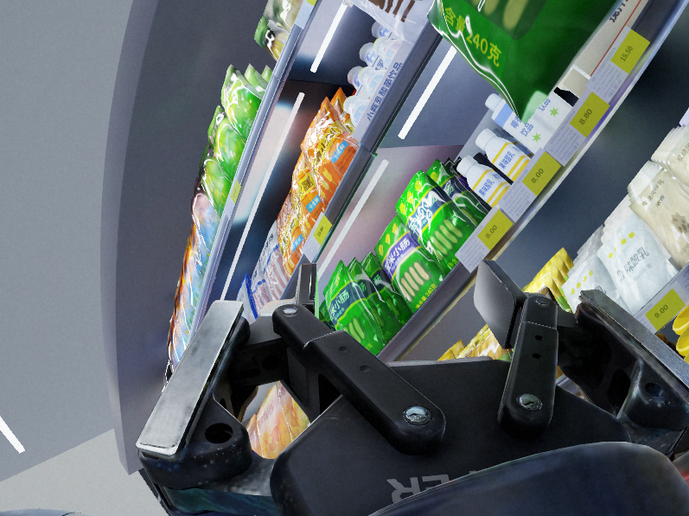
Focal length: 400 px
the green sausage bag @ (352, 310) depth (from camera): 70.6cm
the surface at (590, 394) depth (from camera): 11.1cm
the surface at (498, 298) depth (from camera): 14.4cm
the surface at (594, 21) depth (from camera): 12.0cm
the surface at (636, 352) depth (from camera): 9.1cm
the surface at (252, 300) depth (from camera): 97.2cm
